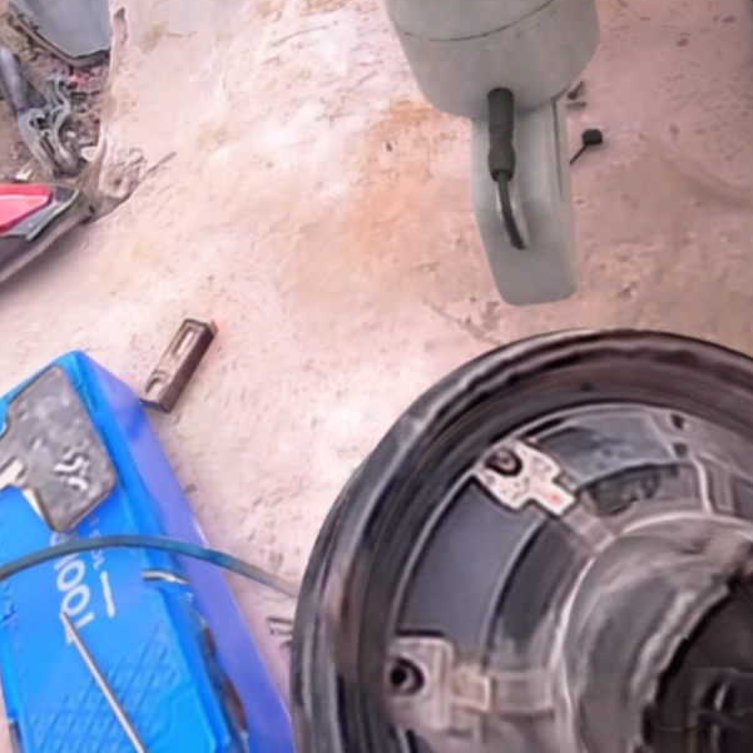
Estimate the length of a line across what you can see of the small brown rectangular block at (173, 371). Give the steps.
True size ≈ 7.5 cm
Opposite edges: (151, 409), (205, 318)
Size in pixels = √((205 − 151)² + (409 − 318)²) = 106 px
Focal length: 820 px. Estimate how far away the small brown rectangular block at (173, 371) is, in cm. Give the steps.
Depth = focal length × true size ÷ size in pixels = 820 × 7.5 ÷ 106 = 58.0 cm
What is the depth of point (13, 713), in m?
0.422
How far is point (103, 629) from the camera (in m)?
0.427
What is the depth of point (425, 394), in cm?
28.0
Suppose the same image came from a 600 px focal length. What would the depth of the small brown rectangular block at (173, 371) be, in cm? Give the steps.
Depth = focal length × true size ÷ size in pixels = 600 × 7.5 ÷ 106 = 42.5 cm
